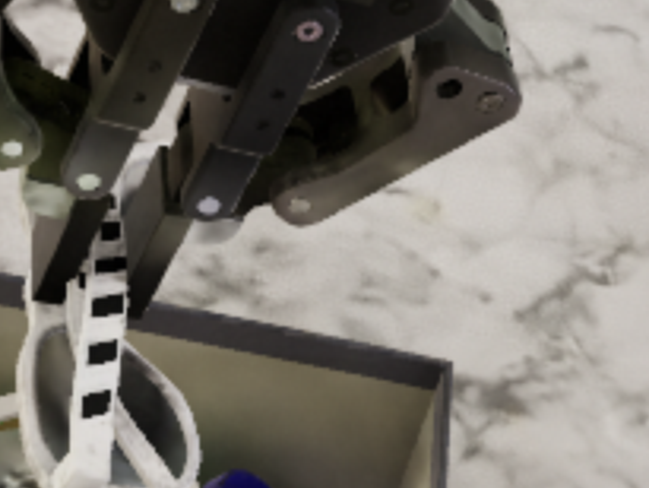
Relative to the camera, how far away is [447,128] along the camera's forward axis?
42.9 centimetres

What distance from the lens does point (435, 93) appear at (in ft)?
1.38

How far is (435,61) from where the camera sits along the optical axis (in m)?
0.42

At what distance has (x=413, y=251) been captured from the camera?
720 millimetres

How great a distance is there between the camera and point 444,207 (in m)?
0.73

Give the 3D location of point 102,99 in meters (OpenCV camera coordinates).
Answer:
(-0.044, -0.028, 0.409)

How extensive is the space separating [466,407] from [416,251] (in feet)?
0.20

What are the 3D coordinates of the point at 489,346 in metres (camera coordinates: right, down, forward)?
(0.055, 0.035, 0.703)

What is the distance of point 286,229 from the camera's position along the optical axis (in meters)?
0.72

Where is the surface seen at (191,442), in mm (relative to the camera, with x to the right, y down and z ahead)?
(-30, 44, 463)

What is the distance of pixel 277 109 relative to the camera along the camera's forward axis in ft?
1.36

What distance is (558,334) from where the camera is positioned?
0.71 m

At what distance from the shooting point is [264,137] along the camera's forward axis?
0.42 metres
